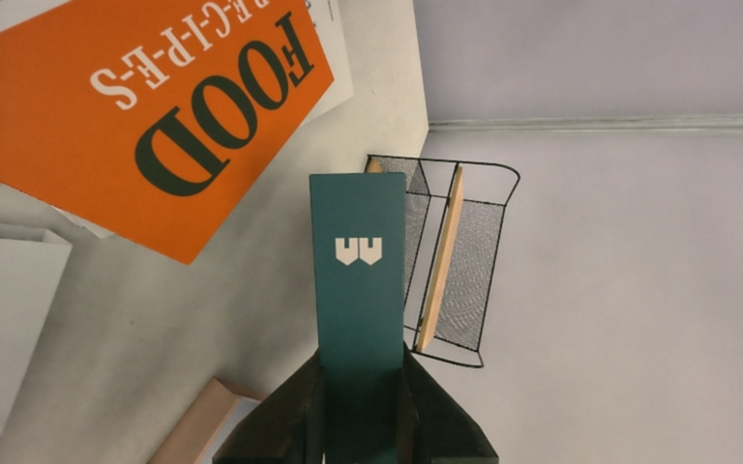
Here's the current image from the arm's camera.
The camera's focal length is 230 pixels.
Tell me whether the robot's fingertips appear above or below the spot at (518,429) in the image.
above

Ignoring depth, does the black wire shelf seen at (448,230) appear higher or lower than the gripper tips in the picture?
higher

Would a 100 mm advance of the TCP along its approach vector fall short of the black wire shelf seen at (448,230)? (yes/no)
yes

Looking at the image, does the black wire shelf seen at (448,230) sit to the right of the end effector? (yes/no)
yes

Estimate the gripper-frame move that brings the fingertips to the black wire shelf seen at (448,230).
121 mm to the right, then 65 mm up, then 208 mm forward

